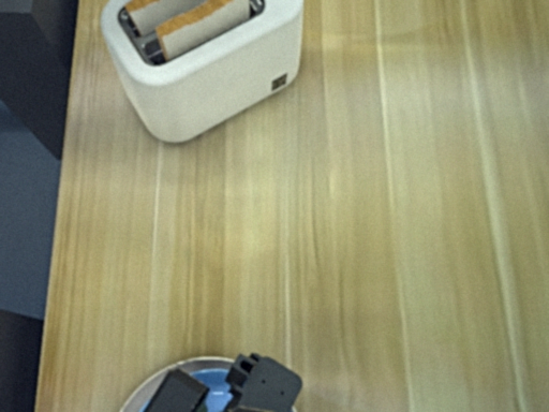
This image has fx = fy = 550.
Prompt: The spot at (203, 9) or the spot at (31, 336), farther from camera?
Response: The spot at (31, 336).

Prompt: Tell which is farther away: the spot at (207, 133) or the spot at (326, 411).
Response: The spot at (207, 133).

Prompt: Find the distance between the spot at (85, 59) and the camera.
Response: Roughly 749 millimetres.

